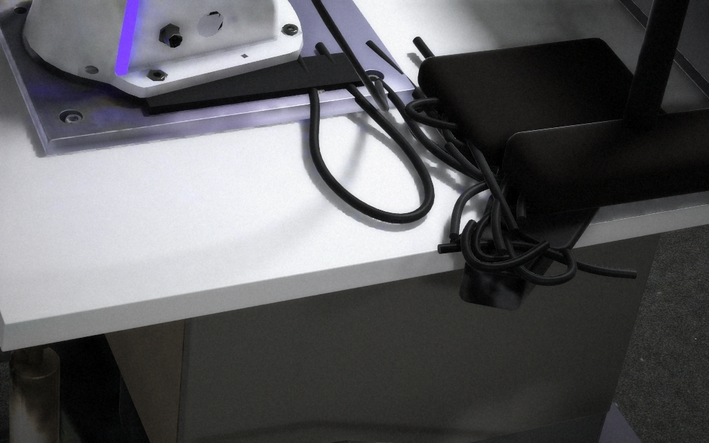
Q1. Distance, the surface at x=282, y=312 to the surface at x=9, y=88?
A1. It comes to 0.9 ft.

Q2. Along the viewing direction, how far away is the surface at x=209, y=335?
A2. Roughly 4.3 ft.

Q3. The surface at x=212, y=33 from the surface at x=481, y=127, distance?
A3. Estimated: 0.7 ft.

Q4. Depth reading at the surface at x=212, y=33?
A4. It's about 4.5 ft away.

